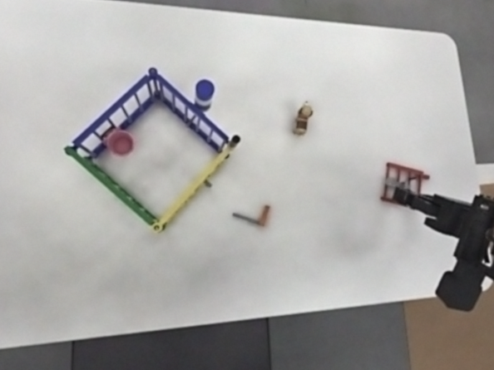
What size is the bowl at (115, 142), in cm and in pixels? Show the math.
True span ≈ 5.7 cm
Opposite edges: (107, 128), (130, 153)
Apparent span = √((130 − 107)² + (153 − 128)²) = 34 px
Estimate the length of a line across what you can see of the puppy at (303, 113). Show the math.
True span ≈ 6.7 cm
Opposite edges: (297, 134), (307, 101)
Apparent span = √((307 − 297)² + (134 − 101)²) = 34 px
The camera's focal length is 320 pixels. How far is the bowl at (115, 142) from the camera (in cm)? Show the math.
Depth = focal length × true span / apparent span = 320 × 5.7 / 34 = 53.6 cm
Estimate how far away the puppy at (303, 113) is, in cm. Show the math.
Depth = focal length × true span / apparent span = 320 × 6.7 / 34 = 63.1 cm
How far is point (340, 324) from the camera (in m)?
1.390
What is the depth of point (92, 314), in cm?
51.3
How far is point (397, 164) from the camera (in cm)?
68.8
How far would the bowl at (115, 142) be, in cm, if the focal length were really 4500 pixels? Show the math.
Depth = focal length × true span / apparent span = 4500 × 5.7 / 34 = 754.4 cm
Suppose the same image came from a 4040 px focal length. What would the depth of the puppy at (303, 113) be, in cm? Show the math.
Depth = focal length × true span / apparent span = 4040 × 6.7 / 34 = 796.1 cm
